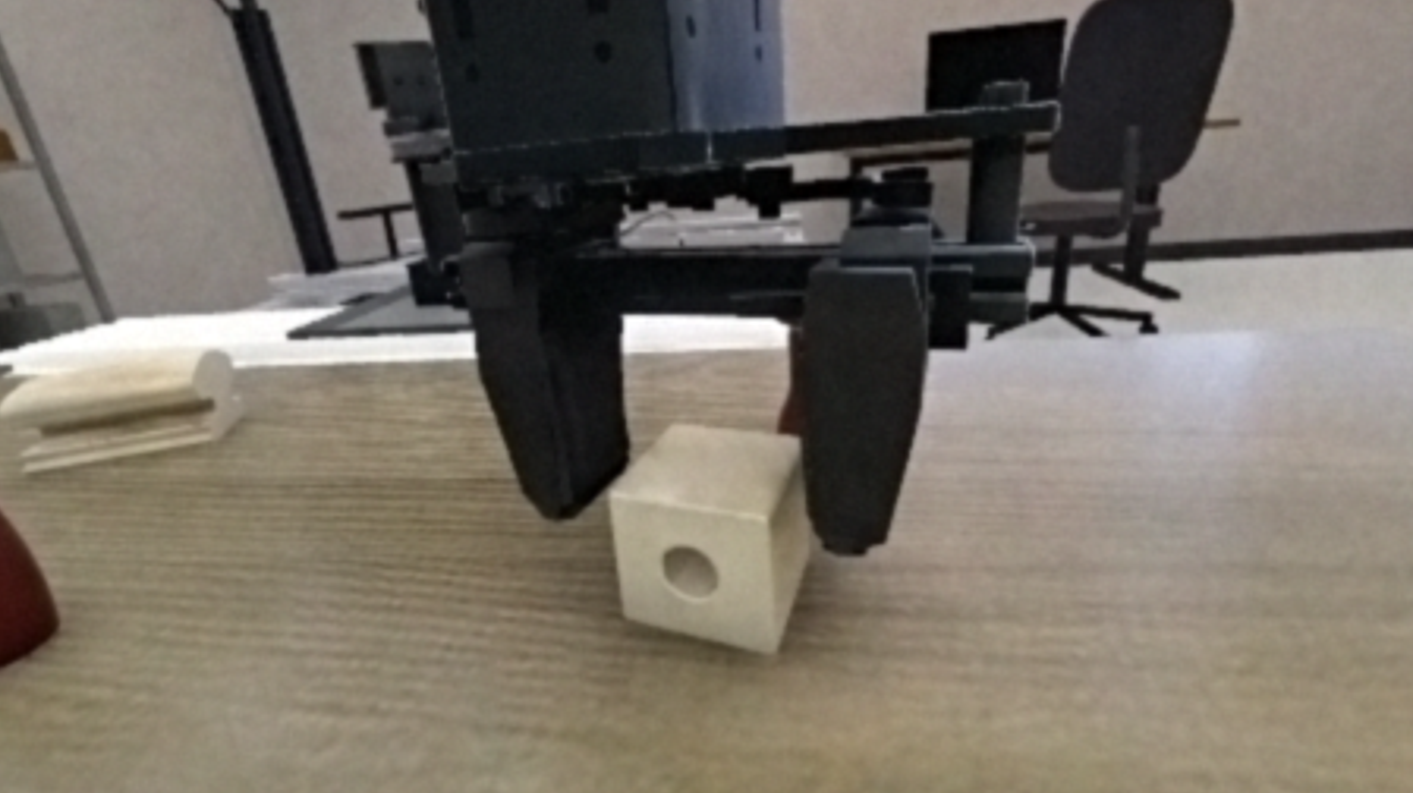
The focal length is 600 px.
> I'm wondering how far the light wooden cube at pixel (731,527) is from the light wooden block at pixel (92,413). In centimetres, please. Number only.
23
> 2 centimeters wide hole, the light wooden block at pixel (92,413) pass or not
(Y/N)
N
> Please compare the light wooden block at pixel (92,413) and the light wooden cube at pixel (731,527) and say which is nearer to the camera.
light wooden cube
